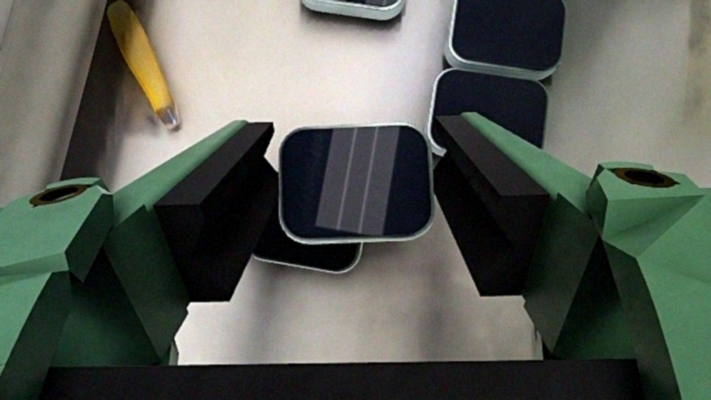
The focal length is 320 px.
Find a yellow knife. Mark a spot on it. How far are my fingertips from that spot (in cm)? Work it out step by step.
Where the fingertips would meet: pixel (354, 150), depth ≈ 10.0 cm
Yellow knife: pixel (142, 49), depth ≈ 14.4 cm
Forward = object depth − fingertip depth = 14.4 − 10.0 = 4.4 cm
Right of the fingertips ≈ -9.6 cm
Down from the fingertips ≈ -5.2 cm
Distance = √(forward² + right² + down²) = √(4.4² + (-9.6)² + (-5.2)²) = 11.8 cm
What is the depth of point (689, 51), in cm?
14.2
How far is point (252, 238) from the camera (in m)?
0.074
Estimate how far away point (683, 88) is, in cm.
14.1
